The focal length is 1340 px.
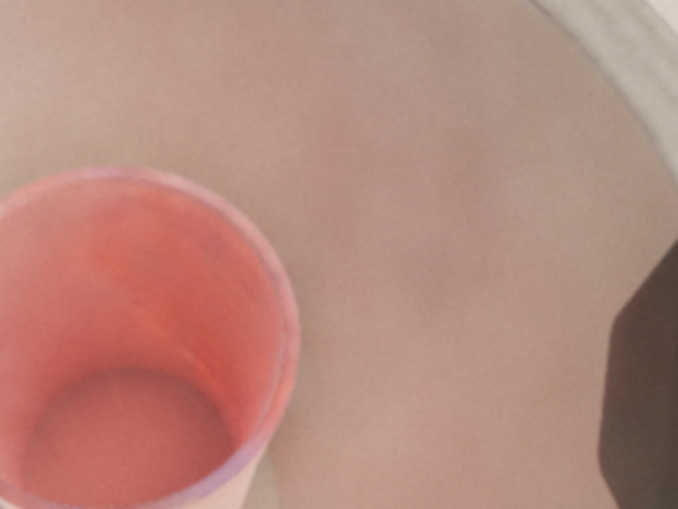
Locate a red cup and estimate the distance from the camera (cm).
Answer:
(69, 334), 18.4 cm

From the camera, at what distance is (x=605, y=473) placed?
0.319 ft

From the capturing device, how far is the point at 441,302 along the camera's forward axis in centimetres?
19.2

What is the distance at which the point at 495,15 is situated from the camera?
0.17 meters

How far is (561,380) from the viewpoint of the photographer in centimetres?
17.7

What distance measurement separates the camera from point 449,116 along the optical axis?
0.606 ft

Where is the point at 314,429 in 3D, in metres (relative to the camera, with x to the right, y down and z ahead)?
(-0.004, 0.026, 0.198)

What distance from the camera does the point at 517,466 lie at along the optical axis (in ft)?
0.59

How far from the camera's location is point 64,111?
197mm

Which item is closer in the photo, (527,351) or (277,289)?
(277,289)

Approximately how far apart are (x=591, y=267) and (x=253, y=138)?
5.5cm

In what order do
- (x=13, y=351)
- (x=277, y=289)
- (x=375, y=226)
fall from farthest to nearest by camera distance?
(x=375, y=226) > (x=13, y=351) > (x=277, y=289)

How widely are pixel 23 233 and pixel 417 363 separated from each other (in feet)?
0.21

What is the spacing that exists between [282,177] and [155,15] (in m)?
0.03

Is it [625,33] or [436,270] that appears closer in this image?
[625,33]

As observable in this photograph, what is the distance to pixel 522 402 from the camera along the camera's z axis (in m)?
0.18

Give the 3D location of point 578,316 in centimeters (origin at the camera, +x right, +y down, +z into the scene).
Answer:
(3.1, 0.8, 17.5)
